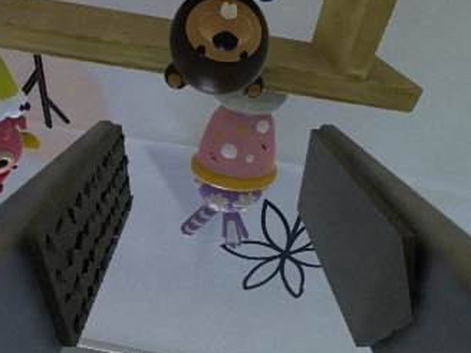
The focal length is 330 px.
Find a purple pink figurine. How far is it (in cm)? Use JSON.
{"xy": [247, 126], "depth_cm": 15.0}
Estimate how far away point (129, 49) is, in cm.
11.5
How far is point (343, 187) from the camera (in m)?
0.06
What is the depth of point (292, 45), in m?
0.15
